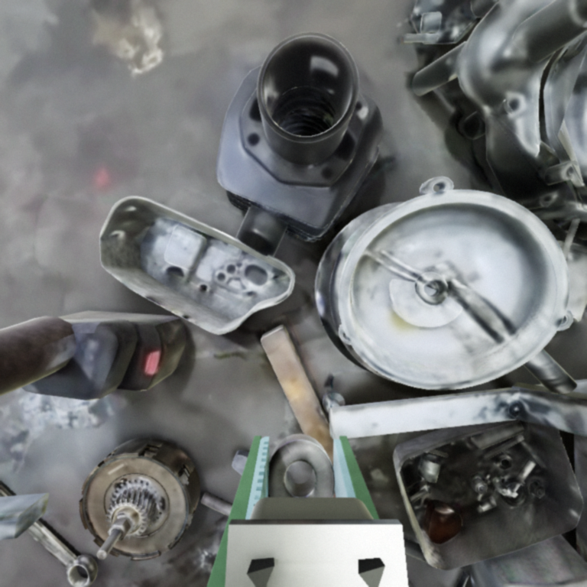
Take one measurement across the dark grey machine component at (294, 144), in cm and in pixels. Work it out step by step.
Physical span ≈ 13.1 cm
Edge pixels: (230, 104), (360, 185)
Span in the image = √((360 - 230)² + (185 - 104)²) = 153 px
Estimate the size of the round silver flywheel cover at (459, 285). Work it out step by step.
Physical span ≈ 14.6 cm
Edge pixels: (456, 388), (462, 189)
Span in the image = √((462 - 456)² + (388 - 189)²) = 199 px
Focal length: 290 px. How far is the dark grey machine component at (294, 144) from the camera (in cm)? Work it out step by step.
Distance from the camera = focal length × physical span / span in the image = 290 × 13.1 / 153 = 24.8 cm
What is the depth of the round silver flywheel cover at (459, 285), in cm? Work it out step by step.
Distance from the camera = focal length × physical span / span in the image = 290 × 14.6 / 199 = 21.3 cm
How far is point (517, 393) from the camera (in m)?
0.284
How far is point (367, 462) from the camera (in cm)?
34.7
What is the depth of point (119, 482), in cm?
32.4
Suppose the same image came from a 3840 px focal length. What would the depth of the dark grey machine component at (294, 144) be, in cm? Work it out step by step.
Distance from the camera = focal length × physical span / span in the image = 3840 × 13.1 / 153 = 328.8 cm
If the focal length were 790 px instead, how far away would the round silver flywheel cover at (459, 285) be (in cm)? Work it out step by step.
Distance from the camera = focal length × physical span / span in the image = 790 × 14.6 / 199 = 58.0 cm
